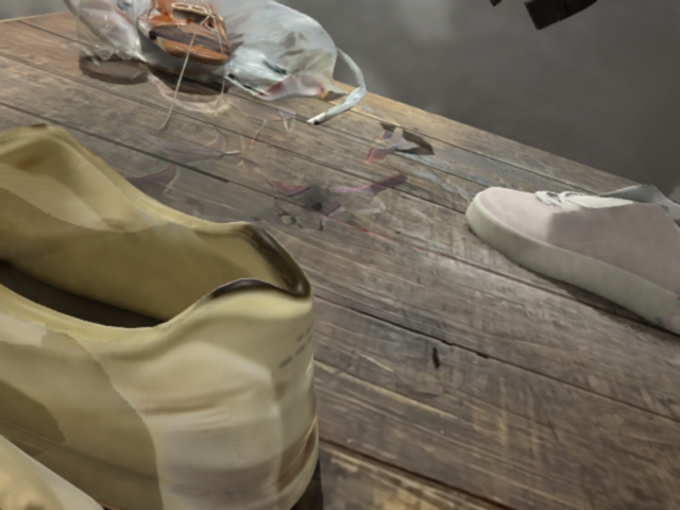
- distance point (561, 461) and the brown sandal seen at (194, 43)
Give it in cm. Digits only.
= 58.2
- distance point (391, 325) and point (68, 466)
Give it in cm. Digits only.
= 20.2
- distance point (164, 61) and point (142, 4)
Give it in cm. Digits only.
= 8.1
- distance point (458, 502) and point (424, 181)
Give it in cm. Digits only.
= 36.4
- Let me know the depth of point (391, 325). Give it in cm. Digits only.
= 31.6
